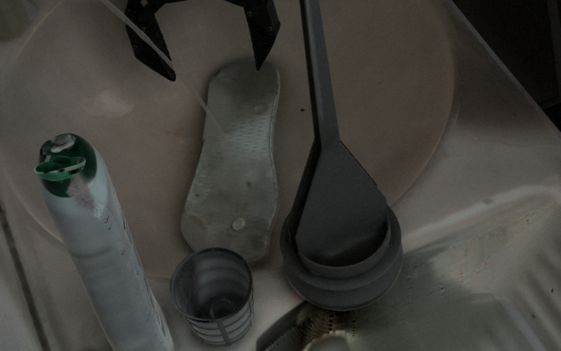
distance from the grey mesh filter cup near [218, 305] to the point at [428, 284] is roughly 18.0 centimetres
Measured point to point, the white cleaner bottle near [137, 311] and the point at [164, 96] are 47.4 centimetres apart.
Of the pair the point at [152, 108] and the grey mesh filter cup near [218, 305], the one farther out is the point at [152, 108].
